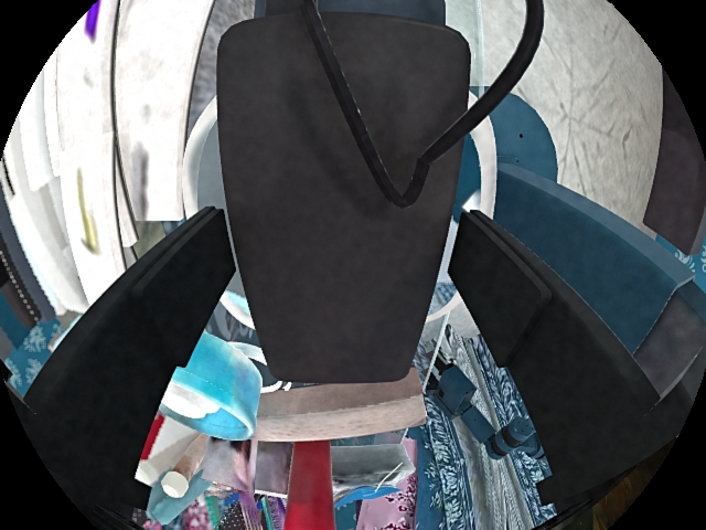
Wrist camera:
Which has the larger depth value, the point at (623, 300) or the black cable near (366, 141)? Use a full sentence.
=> Between the point at (623, 300) and the black cable near (366, 141), the one lying at greater depth is the point at (623, 300).
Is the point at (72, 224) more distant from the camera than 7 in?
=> No
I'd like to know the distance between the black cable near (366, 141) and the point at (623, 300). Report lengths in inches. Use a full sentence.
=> The 3D distance between the black cable near (366, 141) and the point at (623, 300) comes to 14.2 in.
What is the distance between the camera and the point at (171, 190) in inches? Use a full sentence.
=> From the viewpoint of this photo, the point at (171, 190) is 3.8 in away.
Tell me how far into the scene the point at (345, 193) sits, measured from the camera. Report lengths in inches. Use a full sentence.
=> Relative to the camera, the point at (345, 193) sits at a depth of 2.5 in.
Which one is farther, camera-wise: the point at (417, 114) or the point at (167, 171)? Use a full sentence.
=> Depth comparison of the point at (417, 114) and the point at (167, 171): the farther is the point at (167, 171).
